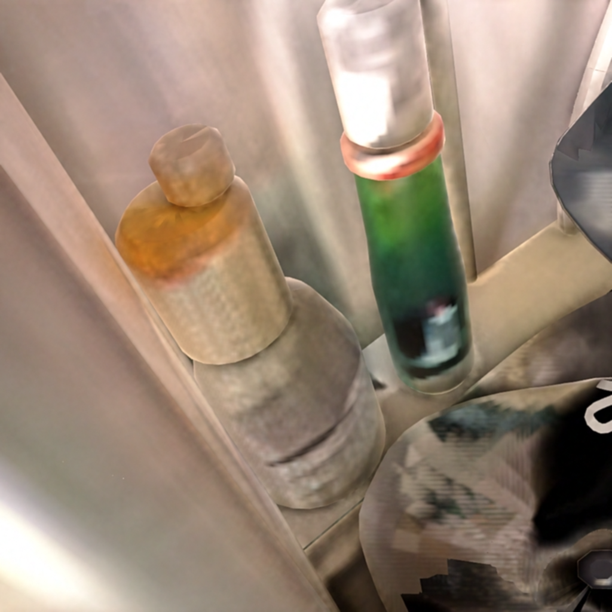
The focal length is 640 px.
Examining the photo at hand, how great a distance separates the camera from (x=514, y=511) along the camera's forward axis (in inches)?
9.07

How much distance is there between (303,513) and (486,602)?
13.4cm

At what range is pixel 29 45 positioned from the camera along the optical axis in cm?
26.5

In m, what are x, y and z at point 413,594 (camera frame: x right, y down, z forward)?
(0.038, 0.103, 0.229)

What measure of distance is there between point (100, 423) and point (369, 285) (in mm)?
362

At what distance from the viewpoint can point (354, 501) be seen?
33.2cm

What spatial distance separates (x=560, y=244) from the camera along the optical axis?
1.329ft

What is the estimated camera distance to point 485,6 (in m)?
0.294

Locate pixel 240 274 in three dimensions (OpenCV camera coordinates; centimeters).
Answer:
(-2.4, -1.2, 23.6)

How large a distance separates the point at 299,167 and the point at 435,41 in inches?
4.32

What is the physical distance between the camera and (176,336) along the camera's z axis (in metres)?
0.260

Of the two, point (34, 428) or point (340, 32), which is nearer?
point (34, 428)

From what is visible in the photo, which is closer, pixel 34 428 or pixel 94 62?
pixel 34 428

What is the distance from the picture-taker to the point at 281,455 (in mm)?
288

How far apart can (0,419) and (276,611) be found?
11.1 cm

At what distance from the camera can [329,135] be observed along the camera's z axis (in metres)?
0.369

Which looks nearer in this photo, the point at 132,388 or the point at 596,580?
the point at 132,388

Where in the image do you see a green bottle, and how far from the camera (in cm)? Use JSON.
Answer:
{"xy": [395, 199], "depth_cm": 26.1}
